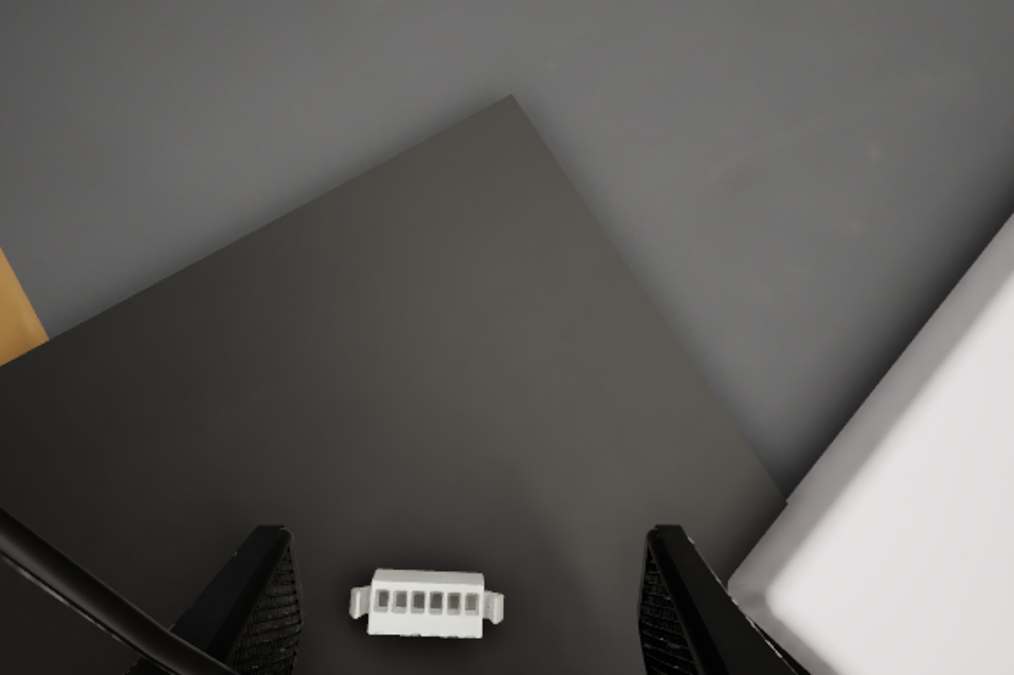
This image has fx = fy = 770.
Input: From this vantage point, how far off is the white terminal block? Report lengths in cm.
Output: 16.0 centimetres.
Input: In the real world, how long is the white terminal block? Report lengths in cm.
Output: 3.1 centimetres end to end.
